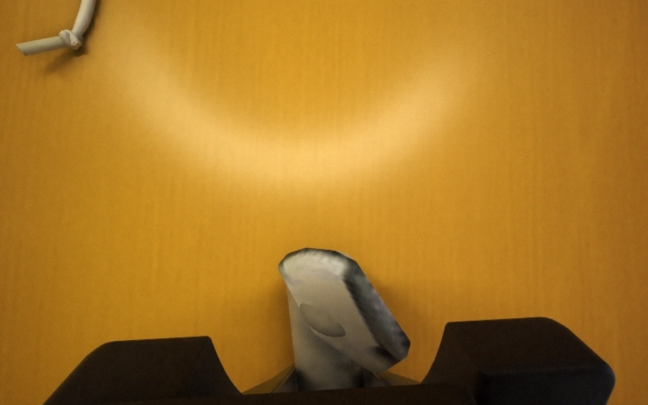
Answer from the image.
Input: Going by the picture from the wrist, should the gripper shift up or shift down to point at the white rope?
Output: up
Input: how far do the fingers have to go forward to get to the white rope
(Unit: cm)
Output: about 8.9 centimetres
Input: To grab the white rope, do I steer left or right?
Output: left
